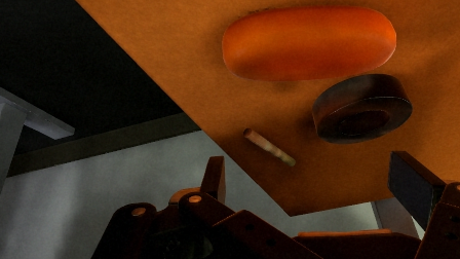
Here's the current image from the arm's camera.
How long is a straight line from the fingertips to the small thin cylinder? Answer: About 2.8 in from the small thin cylinder.
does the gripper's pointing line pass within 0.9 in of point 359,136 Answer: Nope.
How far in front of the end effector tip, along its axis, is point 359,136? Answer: 2.3 in along the approach axis.
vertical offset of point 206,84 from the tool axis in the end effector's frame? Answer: It's 1.4 in up.
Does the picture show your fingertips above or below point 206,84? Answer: The fingertips appear below point 206,84 in the picture.
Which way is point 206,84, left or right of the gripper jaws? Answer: I'm going with left.
